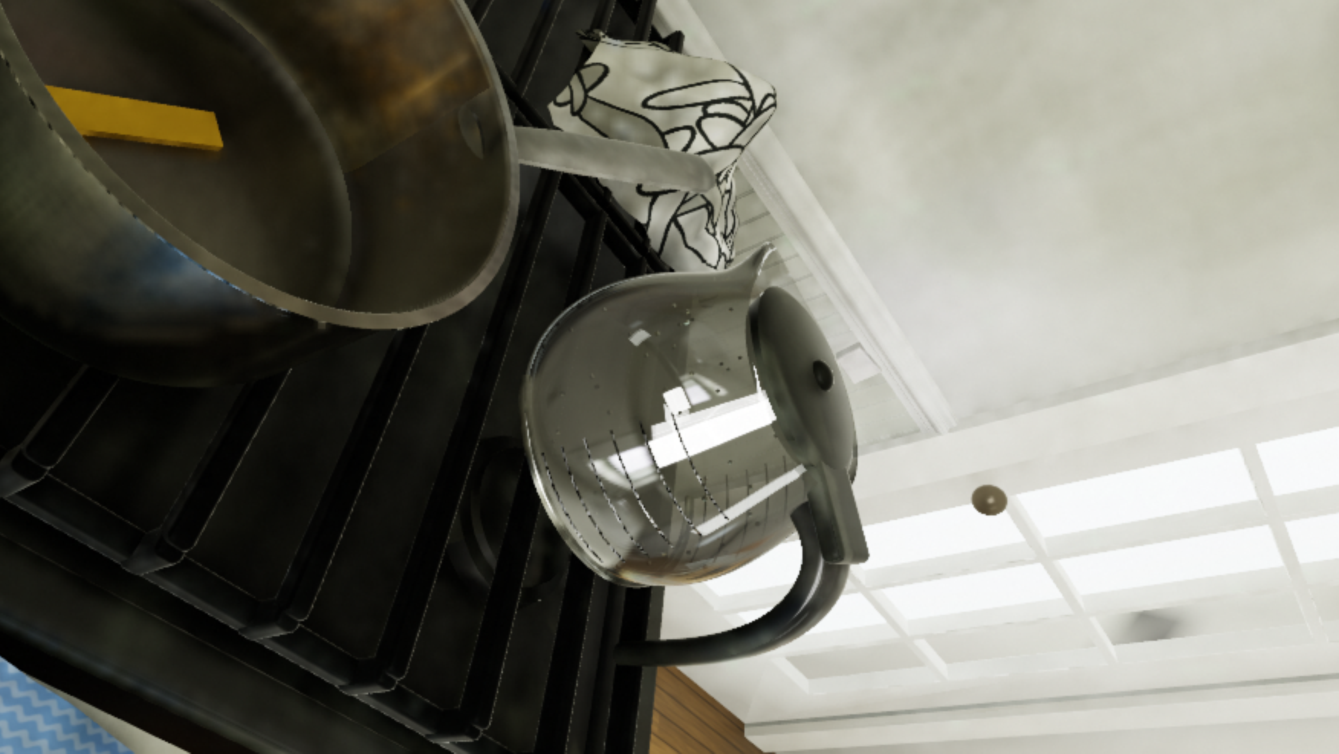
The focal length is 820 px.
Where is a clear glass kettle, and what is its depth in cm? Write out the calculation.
Location: (710, 445)
Edges: (648, 275), (747, 657)
Apparent size = sqrt((747 - 648)^2 + (657 - 275)^2) = 395 px
Physical size ≈ 18.1 cm
Distance = focal length * physical size / apparent size = 820 * 18.1 / 395 = 37.6 cm
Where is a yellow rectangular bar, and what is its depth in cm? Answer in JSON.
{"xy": [116, 121], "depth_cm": 28.8}
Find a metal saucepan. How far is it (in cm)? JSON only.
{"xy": [306, 214], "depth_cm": 35.0}
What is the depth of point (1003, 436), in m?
1.261
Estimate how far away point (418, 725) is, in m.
0.341
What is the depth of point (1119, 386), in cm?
115.8
